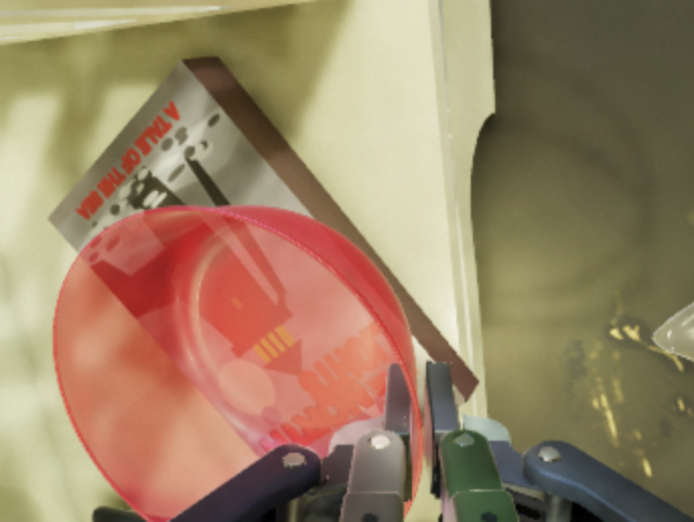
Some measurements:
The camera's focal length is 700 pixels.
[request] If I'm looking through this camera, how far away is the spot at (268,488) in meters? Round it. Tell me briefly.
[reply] Estimated at 0.15 meters.
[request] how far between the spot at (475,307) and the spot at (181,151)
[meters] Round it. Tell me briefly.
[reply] 0.14 meters or so.
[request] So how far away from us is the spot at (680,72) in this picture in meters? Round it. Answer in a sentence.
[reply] It's about 0.30 meters away.
